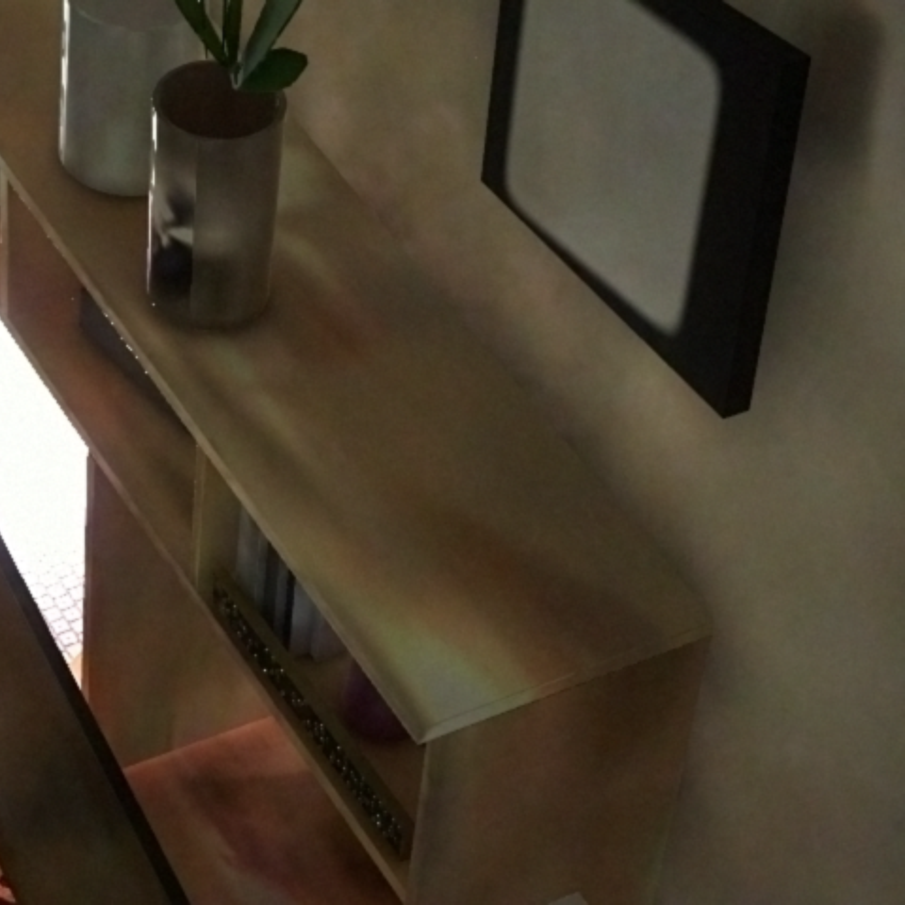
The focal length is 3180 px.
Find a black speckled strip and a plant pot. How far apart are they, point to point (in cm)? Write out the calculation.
Black speckled strip: pixel (391, 828), depth ≈ 259.6 cm
Plant pot: pixel (210, 187), depth ≈ 257.7 cm
Difference across the image ≈ 54.2 cm
Depth difference = 259.6 − 257.7 = 1.9 cm
Straight-line distance = √(difference across the image² + depth difference²) = √(54.2² + 1.9²) = 54.2 cm
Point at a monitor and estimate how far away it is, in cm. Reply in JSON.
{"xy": [40, 807], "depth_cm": 284.4}
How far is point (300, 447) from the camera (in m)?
2.595
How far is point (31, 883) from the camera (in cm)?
291.1
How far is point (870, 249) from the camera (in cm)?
219.1
